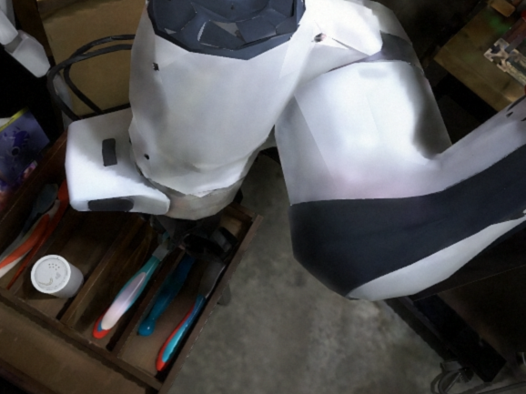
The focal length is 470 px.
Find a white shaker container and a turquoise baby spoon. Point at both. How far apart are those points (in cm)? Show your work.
White shaker container: pixel (78, 278), depth ≈ 57.3 cm
Turquoise baby spoon: pixel (135, 291), depth ≈ 49.8 cm
Offset in the image plane ≈ 8.5 cm
Depth offset = 57.3 - 49.8 = 7.5 cm
Total distance = √(offset in the image plane² + depth offset²) = √(8.5² + 7.5²) = 11.3 cm
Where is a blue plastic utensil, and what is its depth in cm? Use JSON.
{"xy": [179, 274], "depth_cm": 60.5}
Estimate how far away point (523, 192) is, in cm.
18.6
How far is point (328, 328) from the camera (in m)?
1.290
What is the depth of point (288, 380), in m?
1.226
